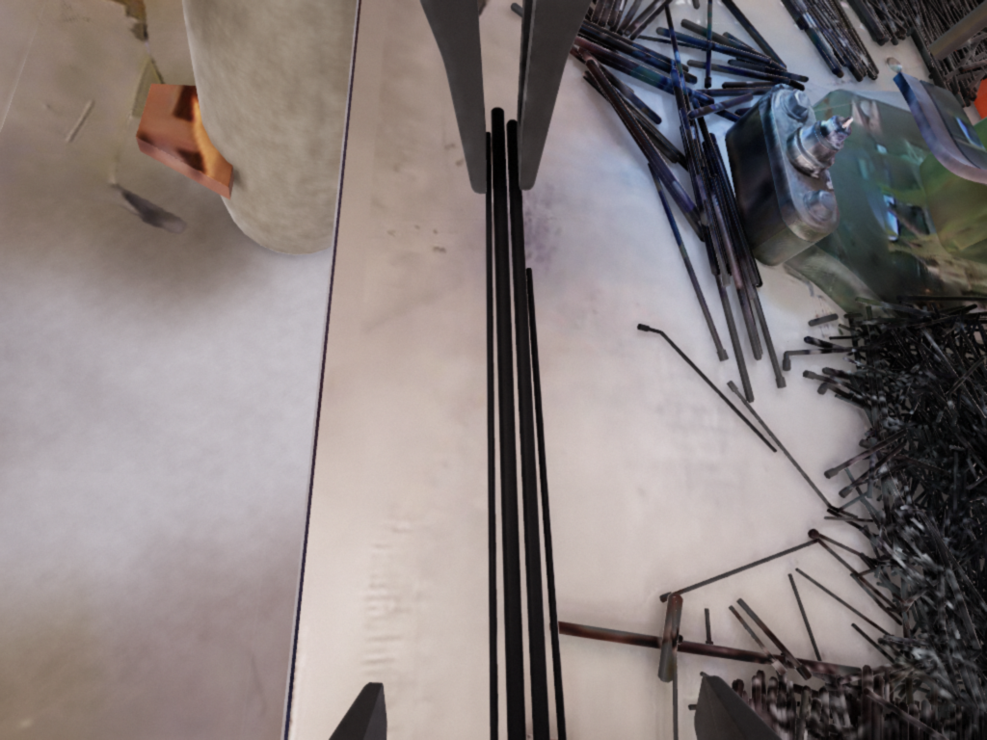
Operator: how far r the fingers from the spot at (x=758, y=168)
Measure in centimeters. Leave out the unit.
Robot: 28.2
Operator: What movement along the gripper's own three axes takes its tips to the spot at (x=852, y=159)? Measure in centimeters.
Robot: 19.3 right, then 8.7 up, then 26.6 forward
Operator: To get the tool pointing straight at the spot at (x=896, y=230), which way do I go and by how much? Measure in centimeters.
Robot: 21.3 right, then 5.1 up
Operator: Along the line the hand is pointing, how far ahead of the fingertips does the spot at (x=896, y=230) lie? Measure in centimeters. Leave out the unit.
Robot: 24.3
